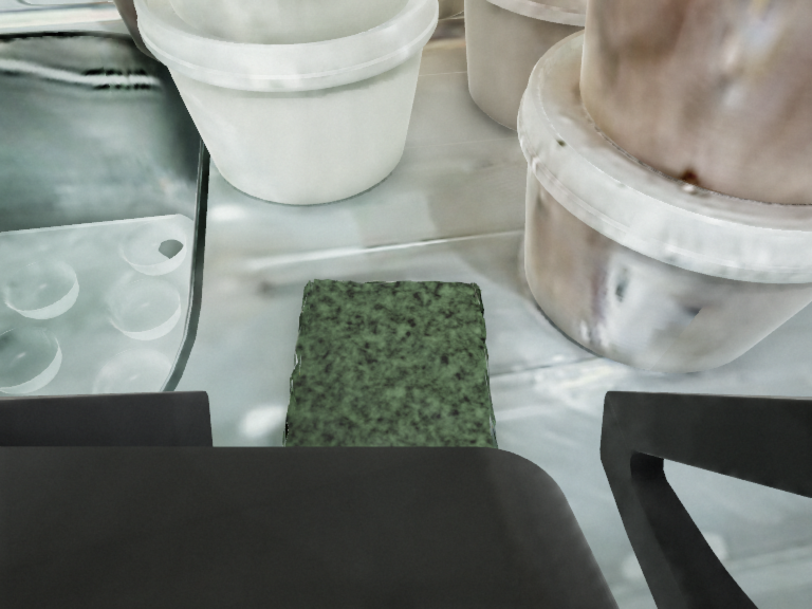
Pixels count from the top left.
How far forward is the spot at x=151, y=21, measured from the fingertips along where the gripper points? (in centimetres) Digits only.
11.1
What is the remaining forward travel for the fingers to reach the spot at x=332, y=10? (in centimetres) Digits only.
10.1
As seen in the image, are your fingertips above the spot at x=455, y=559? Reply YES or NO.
YES
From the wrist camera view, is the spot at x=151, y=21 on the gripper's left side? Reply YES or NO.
YES
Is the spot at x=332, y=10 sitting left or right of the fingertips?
left
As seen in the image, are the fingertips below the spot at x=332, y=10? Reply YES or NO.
YES
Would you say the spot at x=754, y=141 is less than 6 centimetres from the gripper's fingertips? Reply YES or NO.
NO
